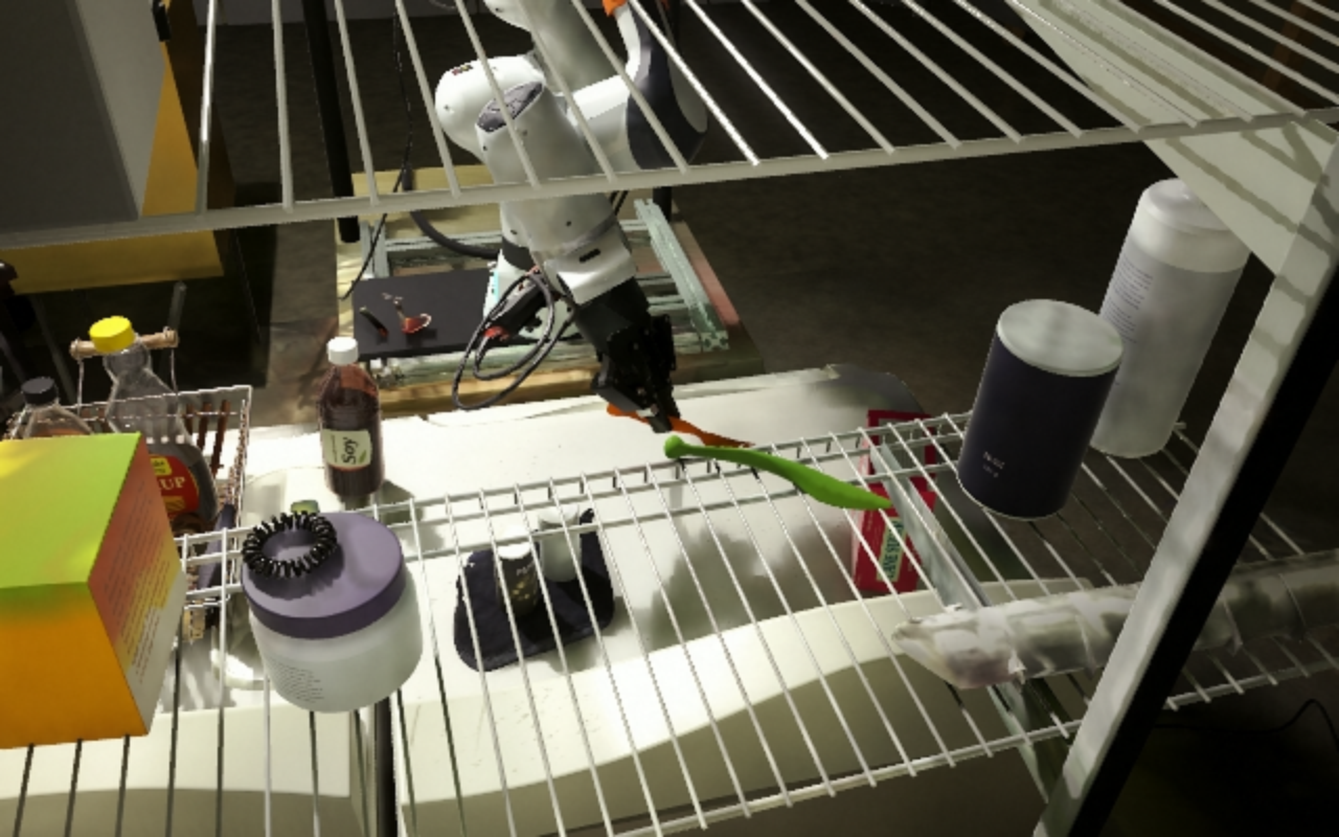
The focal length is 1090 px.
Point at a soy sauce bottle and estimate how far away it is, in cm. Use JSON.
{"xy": [337, 430], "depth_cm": 115.6}
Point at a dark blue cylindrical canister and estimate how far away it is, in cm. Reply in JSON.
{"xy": [1063, 358], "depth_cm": 71.8}
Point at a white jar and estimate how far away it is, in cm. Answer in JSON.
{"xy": [398, 645], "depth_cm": 62.9}
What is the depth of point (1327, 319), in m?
0.43
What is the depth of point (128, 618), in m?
0.60
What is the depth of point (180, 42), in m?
2.30
